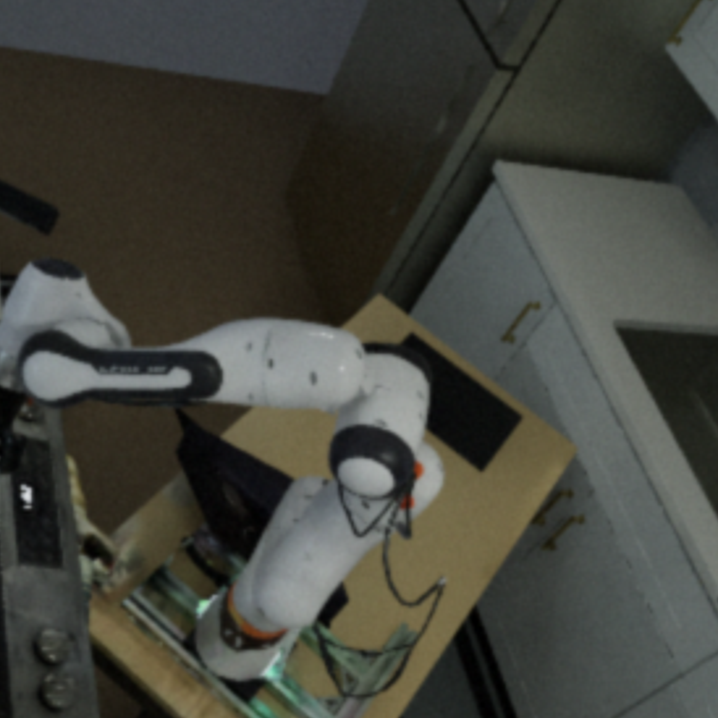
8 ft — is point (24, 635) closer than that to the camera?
yep

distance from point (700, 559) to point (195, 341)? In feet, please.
about 4.4 ft

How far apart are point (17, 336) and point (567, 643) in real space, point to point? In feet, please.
about 5.5 ft

